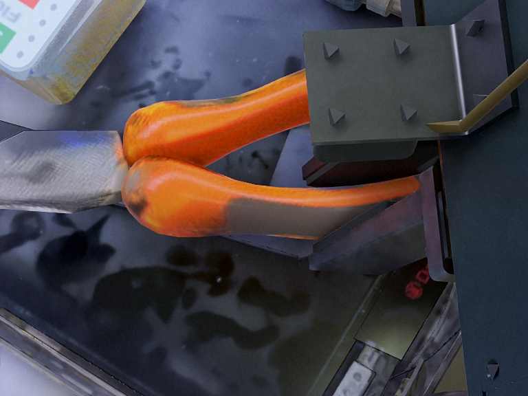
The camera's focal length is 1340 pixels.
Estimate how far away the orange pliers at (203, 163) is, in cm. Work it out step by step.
True size ~ 4.3 cm
Endpoints: (190, 100), (219, 235)
Apparent size = sqrt((219 - 190)**2 + (235 - 100)**2) = 138 px
Distance = focal length * true size / apparent size = 1340 * 4.3 / 138 = 41.8 cm
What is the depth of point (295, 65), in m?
0.445
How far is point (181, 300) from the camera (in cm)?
42.6
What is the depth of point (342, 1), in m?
0.438
